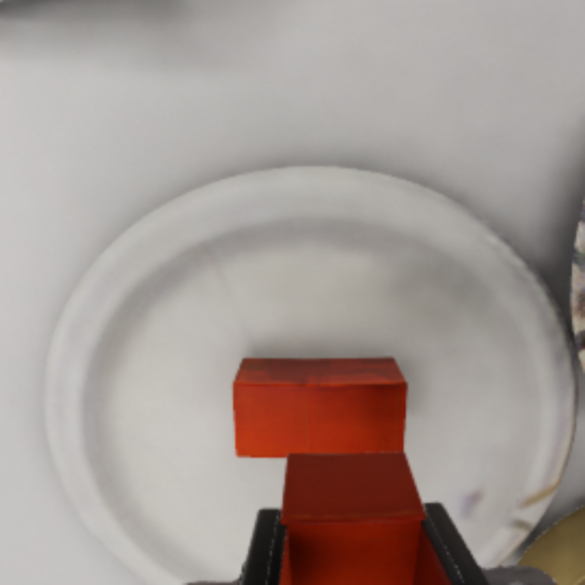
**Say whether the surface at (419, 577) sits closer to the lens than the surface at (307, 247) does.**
yes

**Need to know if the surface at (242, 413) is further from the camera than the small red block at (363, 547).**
yes

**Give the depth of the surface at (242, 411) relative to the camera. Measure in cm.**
17.0 cm from the camera.

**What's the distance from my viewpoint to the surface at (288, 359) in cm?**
Maybe 19.3 cm.

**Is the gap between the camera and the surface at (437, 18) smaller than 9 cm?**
no

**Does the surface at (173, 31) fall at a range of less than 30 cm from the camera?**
yes

